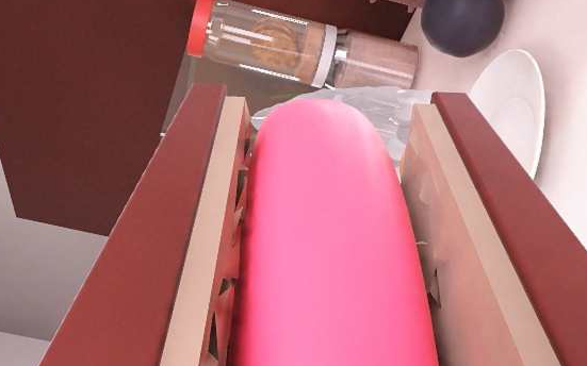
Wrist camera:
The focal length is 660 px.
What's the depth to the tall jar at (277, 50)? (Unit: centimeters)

91.1 cm

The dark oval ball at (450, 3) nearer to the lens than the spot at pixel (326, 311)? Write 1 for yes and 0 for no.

0

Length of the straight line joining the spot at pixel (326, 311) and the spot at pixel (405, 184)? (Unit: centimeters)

2.7 cm

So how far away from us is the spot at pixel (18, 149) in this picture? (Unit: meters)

1.508 m

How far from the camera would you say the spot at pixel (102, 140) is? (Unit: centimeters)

143.8 cm

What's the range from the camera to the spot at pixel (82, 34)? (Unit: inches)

46.0 in

